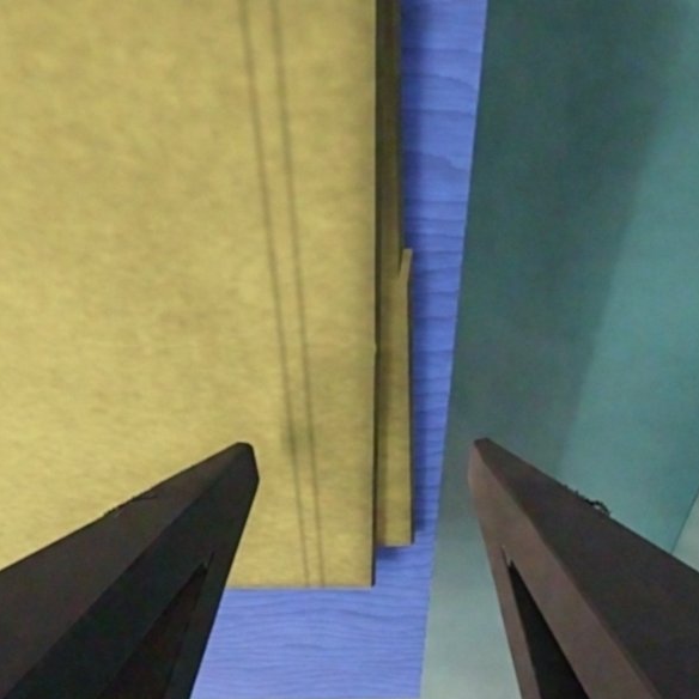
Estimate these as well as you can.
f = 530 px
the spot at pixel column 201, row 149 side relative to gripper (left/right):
left
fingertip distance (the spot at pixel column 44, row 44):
81 millimetres
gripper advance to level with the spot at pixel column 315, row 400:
7 millimetres
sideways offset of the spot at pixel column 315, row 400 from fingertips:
10 millimetres to the left
